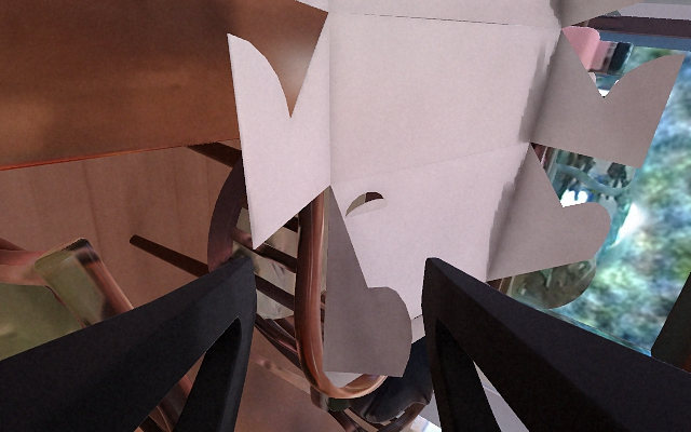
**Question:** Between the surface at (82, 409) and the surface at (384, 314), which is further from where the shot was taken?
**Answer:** The surface at (384, 314).

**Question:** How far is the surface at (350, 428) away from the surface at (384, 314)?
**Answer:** 65.1 inches.

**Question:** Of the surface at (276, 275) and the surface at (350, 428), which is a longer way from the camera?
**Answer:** The surface at (350, 428).

